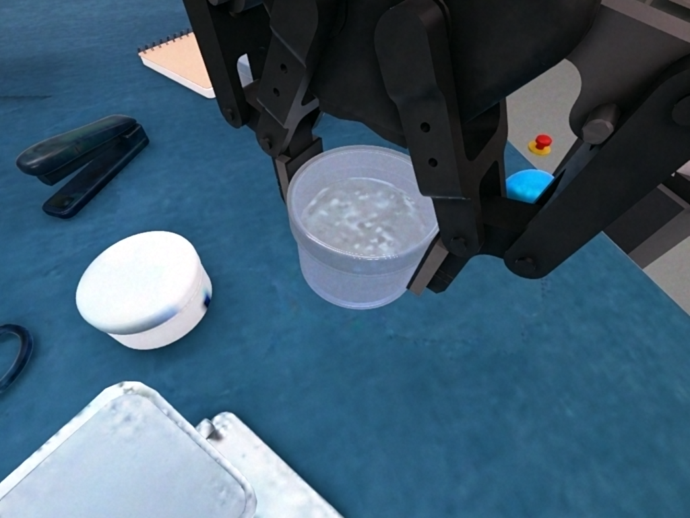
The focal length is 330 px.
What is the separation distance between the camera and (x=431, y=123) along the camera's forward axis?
0.247 ft

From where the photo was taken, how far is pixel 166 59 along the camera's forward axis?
0.447 metres

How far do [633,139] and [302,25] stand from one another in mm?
71

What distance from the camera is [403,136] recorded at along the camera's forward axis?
9.1 centimetres

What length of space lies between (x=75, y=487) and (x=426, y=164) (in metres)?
0.154

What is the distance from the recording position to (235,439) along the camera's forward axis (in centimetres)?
19.6

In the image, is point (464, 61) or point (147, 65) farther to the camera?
point (147, 65)

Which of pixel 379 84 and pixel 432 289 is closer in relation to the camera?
pixel 379 84

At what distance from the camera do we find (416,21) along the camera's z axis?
0.061 metres

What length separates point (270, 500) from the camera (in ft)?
0.589

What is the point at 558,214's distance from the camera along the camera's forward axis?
0.077 meters

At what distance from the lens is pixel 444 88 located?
0.226 ft

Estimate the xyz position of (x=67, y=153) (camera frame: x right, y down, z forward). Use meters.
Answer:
(-0.236, -0.089, 0.282)

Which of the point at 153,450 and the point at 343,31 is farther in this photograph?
the point at 153,450

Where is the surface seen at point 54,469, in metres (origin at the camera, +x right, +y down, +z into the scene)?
(-0.096, 0.069, 0.110)

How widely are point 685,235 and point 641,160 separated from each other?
1.802 ft
